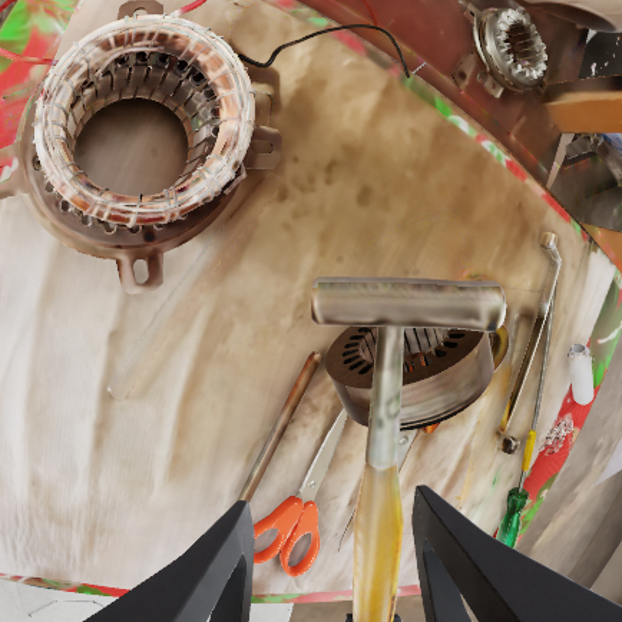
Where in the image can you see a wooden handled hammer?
[420,298]

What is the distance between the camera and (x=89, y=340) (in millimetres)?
217

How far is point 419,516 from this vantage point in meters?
0.095

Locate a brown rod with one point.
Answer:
[270,445]

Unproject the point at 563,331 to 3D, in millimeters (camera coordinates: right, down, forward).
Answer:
(260, 12, 382)

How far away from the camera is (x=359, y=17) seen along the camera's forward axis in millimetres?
324

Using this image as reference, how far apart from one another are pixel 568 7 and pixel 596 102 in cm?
11.1

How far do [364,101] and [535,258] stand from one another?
0.207 m

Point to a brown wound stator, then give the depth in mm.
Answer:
(65, 93), 119 mm

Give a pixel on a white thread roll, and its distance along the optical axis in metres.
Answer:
[581,353], 0.373 metres

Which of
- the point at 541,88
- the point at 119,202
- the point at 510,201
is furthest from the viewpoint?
the point at 541,88

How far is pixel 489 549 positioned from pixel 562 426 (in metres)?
0.450

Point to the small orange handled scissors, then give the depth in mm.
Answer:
(297, 510), 282 mm

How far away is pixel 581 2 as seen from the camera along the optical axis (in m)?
0.291

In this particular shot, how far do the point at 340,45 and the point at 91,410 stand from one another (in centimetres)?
27.2

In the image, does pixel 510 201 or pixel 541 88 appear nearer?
pixel 510 201

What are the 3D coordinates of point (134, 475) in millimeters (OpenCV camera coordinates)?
(-116, 101, 240)

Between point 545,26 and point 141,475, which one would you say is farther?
point 545,26

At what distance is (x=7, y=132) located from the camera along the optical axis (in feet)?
0.579

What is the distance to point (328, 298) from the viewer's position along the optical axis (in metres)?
0.133

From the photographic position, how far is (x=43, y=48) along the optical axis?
0.567ft

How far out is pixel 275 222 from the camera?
0.812 feet
